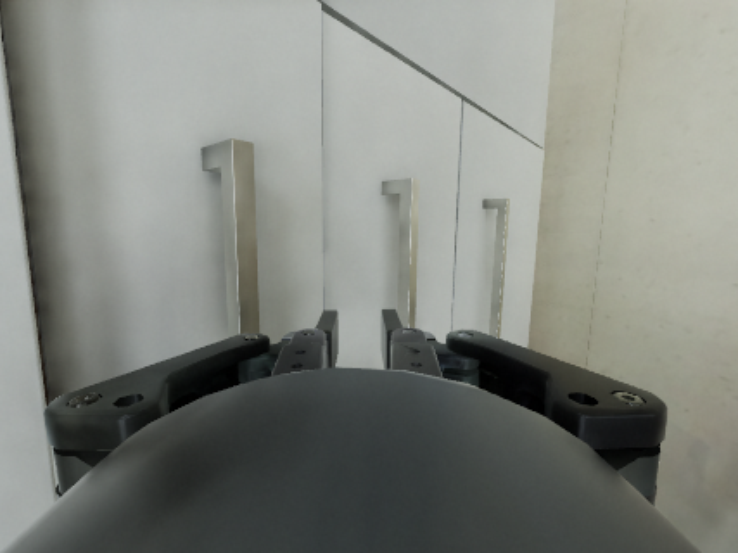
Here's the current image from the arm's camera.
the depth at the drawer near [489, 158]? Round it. 48cm
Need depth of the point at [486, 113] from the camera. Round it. 46cm
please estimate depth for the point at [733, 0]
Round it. 56cm
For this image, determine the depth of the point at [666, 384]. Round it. 66cm
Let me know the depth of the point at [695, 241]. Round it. 61cm
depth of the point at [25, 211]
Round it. 13cm
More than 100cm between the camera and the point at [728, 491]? No
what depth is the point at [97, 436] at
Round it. 7cm
